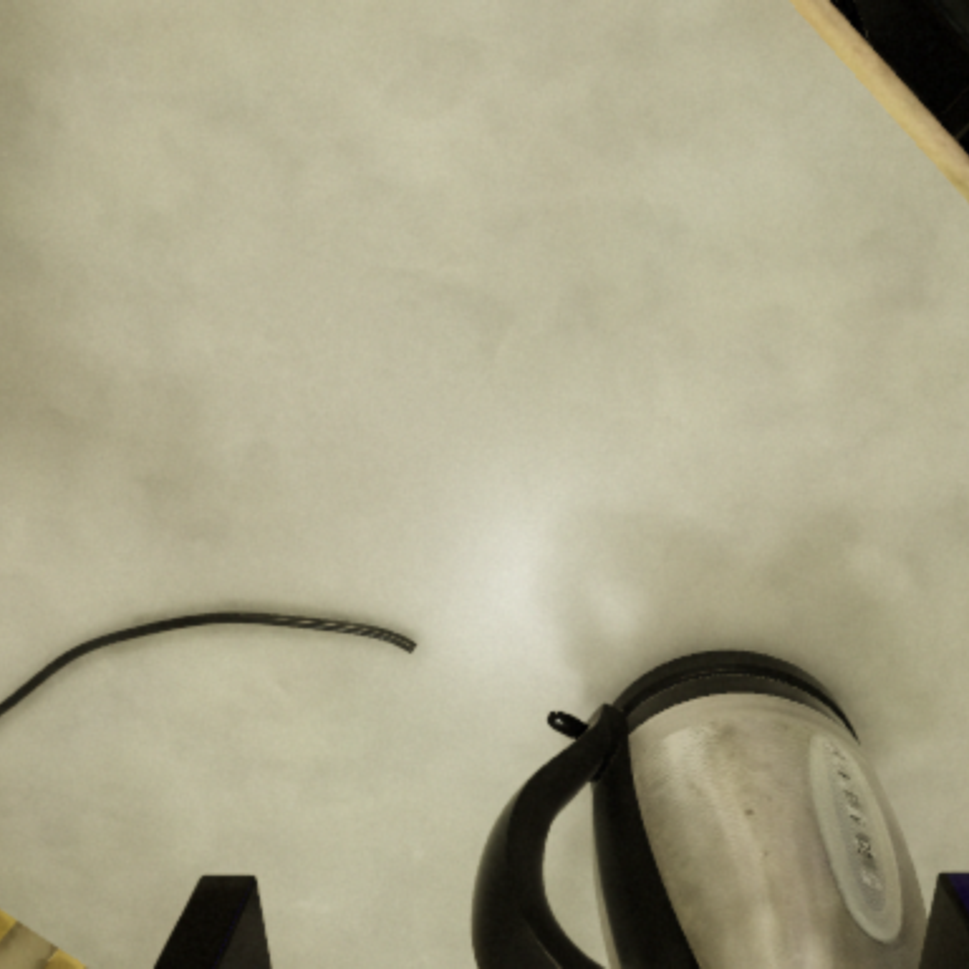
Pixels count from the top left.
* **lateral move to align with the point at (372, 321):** left 10.3 centimeters
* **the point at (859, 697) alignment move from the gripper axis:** right 17.3 centimeters, then down 18.9 centimeters
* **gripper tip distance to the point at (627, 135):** 34.9 centimeters
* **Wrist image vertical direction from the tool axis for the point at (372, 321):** up
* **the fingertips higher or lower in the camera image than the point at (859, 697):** lower
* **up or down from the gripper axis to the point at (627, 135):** up
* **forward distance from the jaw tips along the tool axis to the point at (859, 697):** 30.6 centimeters
